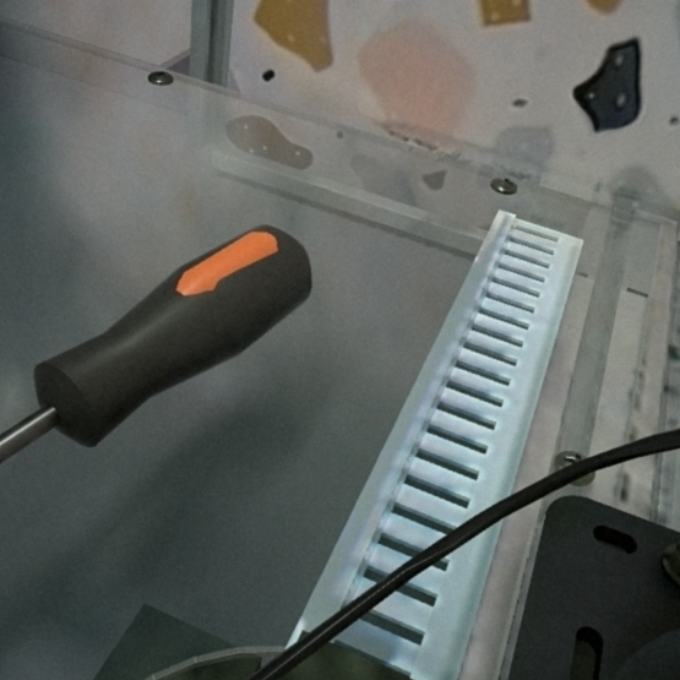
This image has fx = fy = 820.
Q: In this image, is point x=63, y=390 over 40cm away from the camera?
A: No.
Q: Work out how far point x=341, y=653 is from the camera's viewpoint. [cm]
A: 18.7
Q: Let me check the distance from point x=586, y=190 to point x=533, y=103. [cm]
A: 4.9
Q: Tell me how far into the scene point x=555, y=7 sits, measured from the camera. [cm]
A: 34.9
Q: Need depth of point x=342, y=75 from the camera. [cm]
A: 39.9
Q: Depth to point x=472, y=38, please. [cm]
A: 36.8
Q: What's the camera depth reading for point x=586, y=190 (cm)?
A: 38.8
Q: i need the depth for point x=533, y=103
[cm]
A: 37.4
